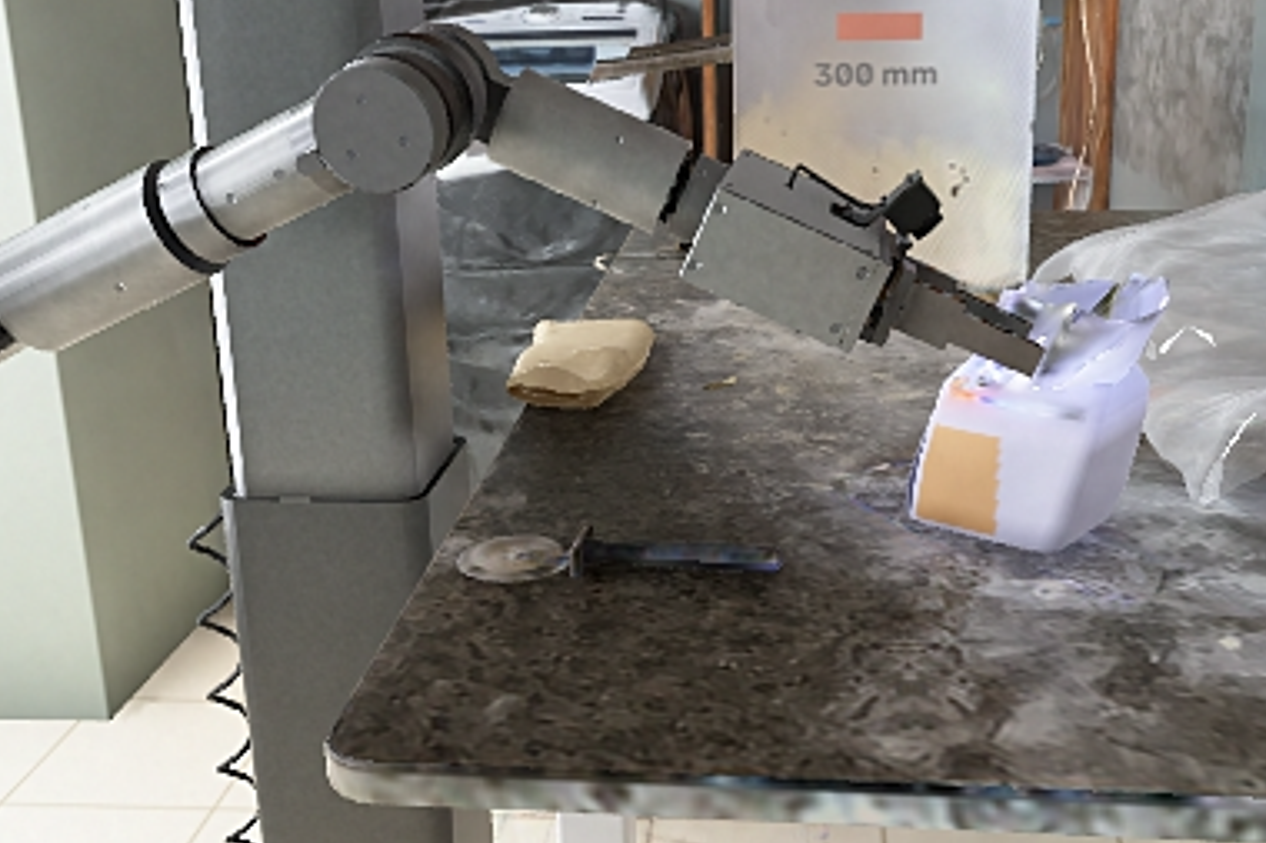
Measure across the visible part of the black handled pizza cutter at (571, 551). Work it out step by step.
Real span ≈ 17.7 cm
Edges: (460, 557), (747, 543)
Span in pixels = √((747 − 460)² + (557 − 543)²) = 287 px
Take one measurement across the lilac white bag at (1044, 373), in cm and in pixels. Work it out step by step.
Real span ≈ 17.5 cm
Edges: (1002, 542), (1067, 283)
Span in pixels = √((1067 − 1002)² + (542 − 283)²) = 267 px
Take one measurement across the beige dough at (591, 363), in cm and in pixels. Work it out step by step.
Real span ≈ 10.7 cm
Edges: (516, 363), (642, 363)
Span in pixels = 642 − 516 = 126 px
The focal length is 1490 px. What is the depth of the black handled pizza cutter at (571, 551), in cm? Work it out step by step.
Distance = focal length × real span / span in pixels = 1490 × 17.7 / 287 = 91.9 cm
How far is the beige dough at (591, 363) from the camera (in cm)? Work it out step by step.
Distance = focal length × real span / span in pixels = 1490 × 10.7 / 126 = 126.5 cm
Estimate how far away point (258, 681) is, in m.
1.16
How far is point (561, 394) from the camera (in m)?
1.19
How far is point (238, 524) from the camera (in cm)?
112.1
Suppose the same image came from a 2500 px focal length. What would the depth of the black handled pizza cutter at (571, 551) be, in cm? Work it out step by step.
Distance = focal length × real span / span in pixels = 2500 × 17.7 / 287 = 154.2 cm
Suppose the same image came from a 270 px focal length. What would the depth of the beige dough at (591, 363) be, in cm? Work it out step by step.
Distance = focal length × real span / span in pixels = 270 × 10.7 / 126 = 22.9 cm
